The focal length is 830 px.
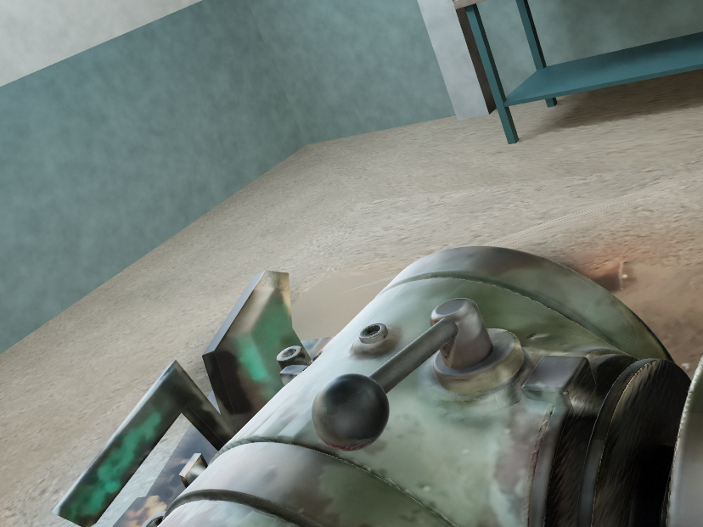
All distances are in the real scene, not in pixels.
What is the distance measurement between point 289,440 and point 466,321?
0.259 ft

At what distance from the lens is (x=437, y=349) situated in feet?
0.922

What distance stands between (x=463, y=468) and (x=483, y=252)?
0.133m

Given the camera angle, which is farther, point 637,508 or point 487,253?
point 487,253

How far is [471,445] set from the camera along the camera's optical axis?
29.0cm

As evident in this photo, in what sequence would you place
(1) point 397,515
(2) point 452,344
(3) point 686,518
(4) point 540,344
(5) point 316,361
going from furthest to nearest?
(5) point 316,361 > (4) point 540,344 > (2) point 452,344 > (1) point 397,515 > (3) point 686,518

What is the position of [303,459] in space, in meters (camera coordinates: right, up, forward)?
(-0.017, -0.069, 0.293)

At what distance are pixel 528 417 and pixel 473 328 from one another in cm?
3.6

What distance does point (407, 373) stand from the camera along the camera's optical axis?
26.4cm

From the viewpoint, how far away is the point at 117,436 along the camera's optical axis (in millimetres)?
1838

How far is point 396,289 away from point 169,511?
5.69 inches

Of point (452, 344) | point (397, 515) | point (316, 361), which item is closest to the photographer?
point (397, 515)

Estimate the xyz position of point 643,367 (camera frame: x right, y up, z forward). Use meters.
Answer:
(0.104, -0.037, 0.299)

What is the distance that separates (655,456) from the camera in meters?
0.297

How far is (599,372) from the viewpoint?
305 mm

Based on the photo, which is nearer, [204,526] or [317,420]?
[317,420]

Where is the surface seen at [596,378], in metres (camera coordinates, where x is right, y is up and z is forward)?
(0.088, -0.041, 0.302)

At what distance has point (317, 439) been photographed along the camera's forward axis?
300 millimetres

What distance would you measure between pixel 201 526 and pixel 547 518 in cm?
11.5

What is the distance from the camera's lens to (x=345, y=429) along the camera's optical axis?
231 mm

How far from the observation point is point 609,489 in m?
0.273

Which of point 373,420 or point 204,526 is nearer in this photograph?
point 373,420

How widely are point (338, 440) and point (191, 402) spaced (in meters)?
1.869
